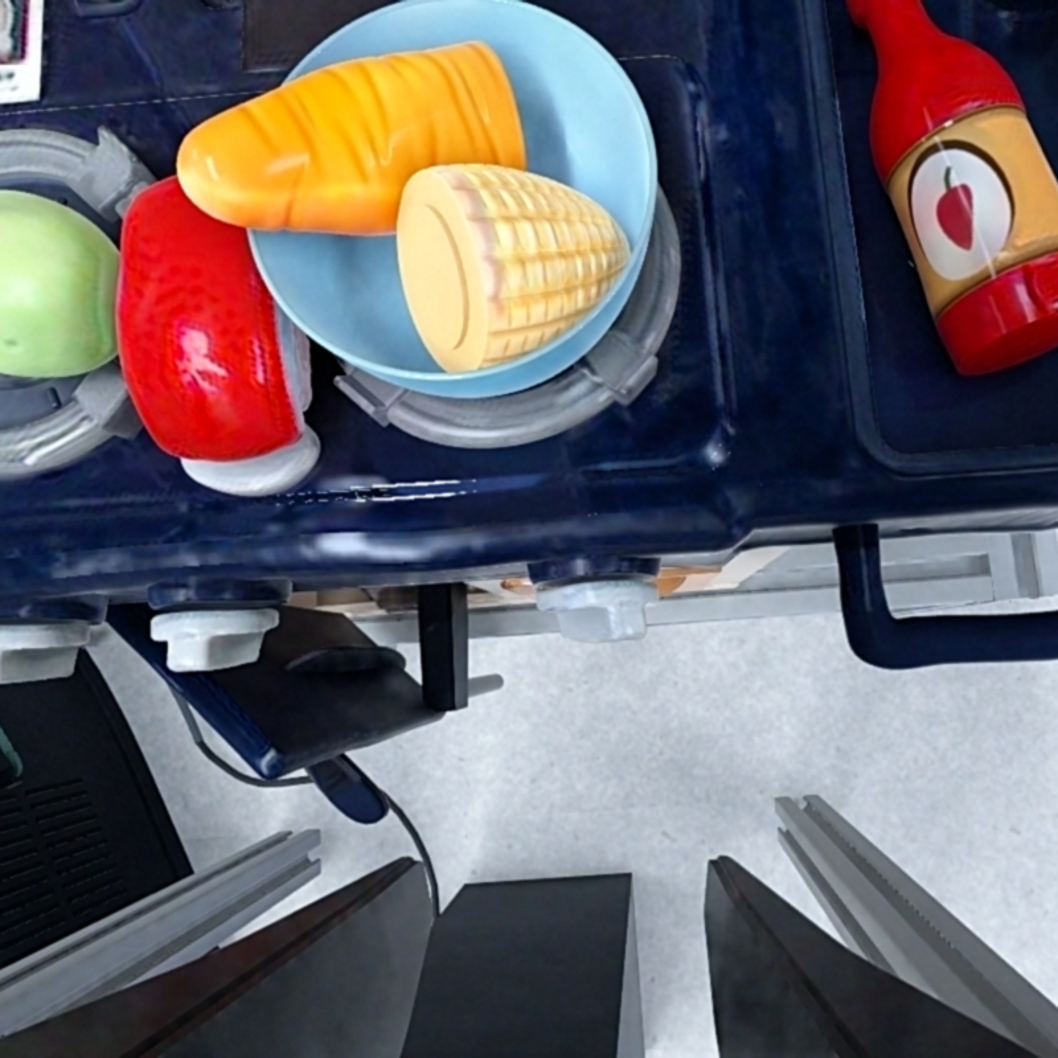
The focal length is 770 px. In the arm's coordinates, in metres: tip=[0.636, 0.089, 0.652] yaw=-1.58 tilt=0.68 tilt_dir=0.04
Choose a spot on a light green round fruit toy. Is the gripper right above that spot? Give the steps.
Light green round fruit toy: at (9, 296)
Where the gripper would land: (638, 681)
Error right in the picture: about -0.098 m
Error up in the picture: about 0.088 m
Picture right, in the arm's axes = (cos(yaw), sin(yaw)) = (cos(-1.58), sin(-1.58)) = (-0.009, -1.000)
Picture up, in the arm's axes = (-sin(yaw), cos(yaw)) = (1.000, -0.009)
Move = error right * picture right + error up * picture up = -0.098 * (-0.009, -1.000) + 0.088 * (1.000, -0.009) = (0.089, 0.097) m
Goal = tip + move = (0.636, 0.089) + (0.089, 0.097) = (0.725, 0.186) m
Distance to move = sqrt(0.089^2 + 0.097^2) = 0.132 m
Lined up (within 0.02 m)? 0.132 >= 0.02, so no
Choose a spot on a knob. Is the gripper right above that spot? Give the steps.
Knob: at (602, 623)
Where the gripper would land: (638, 681)
Error right in the picture: about 0.000 m
Error up in the picture: about 0.035 m
Picture right, in the arm's axes = (cos(yaw), sin(yaw)) = (cos(-1.58), sin(-1.58)) = (-0.009, -1.000)
Picture up, in the arm's axes = (-sin(yaw), cos(yaw)) = (1.000, -0.009)
Move = error right * picture right + error up * picture up = 0.000 * (-0.009, -1.000) + 0.035 * (1.000, -0.009) = (0.035, 0.000) m
Goal = tip + move = (0.636, 0.089) + (0.035, 0.000) = (0.671, 0.089) m
Distance to move = sqrt(0.035^2 + 0.000^2) = 0.035 m
Lined up (within 0.02 m)? 0.035 >= 0.02, so no
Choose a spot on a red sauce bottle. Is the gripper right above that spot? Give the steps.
Red sauce bottle: at (976, 228)
Where the gripper would land: (638, 681)
Error right in the picture: about 0.079 m
Error up in the picture: about 0.117 m
Picture right, in the arm's axes = (cos(yaw), sin(yaw)) = (cos(-1.58), sin(-1.58)) = (-0.009, -1.000)
Picture up, in the arm's axes = (-sin(yaw), cos(yaw)) = (1.000, -0.009)
Move = error right * picture right + error up * picture up = 0.079 * (-0.009, -1.000) + 0.117 * (1.000, -0.009) = (0.116, -0.080) m
Goal = tip + move = (0.636, 0.089) + (0.116, -0.080) = (0.752, 0.009) m
Distance to move = sqrt(0.116^2 + (-0.080)^2) = 0.141 m
Lined up (within 0.02 m)? 0.141 >= 0.02, so no
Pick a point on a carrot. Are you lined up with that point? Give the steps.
Carrot: at (365, 117)
Where the gripper would land: (638, 681)
Error right in the picture: about -0.036 m
Error up in the picture: about 0.115 m
Picture right, in the arm's axes = (cos(yaw), sin(yaw)) = (cos(-1.58), sin(-1.58)) = (-0.009, -1.000)
Picture up, in the arm's axes = (-sin(yaw), cos(yaw)) = (1.000, -0.009)
Move = error right * picture right + error up * picture up = -0.036 * (-0.009, -1.000) + 0.115 * (1.000, -0.009) = (0.115, 0.035) m
Goal = tip + move = (0.636, 0.089) + (0.115, 0.035) = (0.751, 0.124) m
Distance to move = sqrt(0.115^2 + 0.035^2) = 0.120 m
Lined up (within 0.02 m)? 0.120 >= 0.02, so no
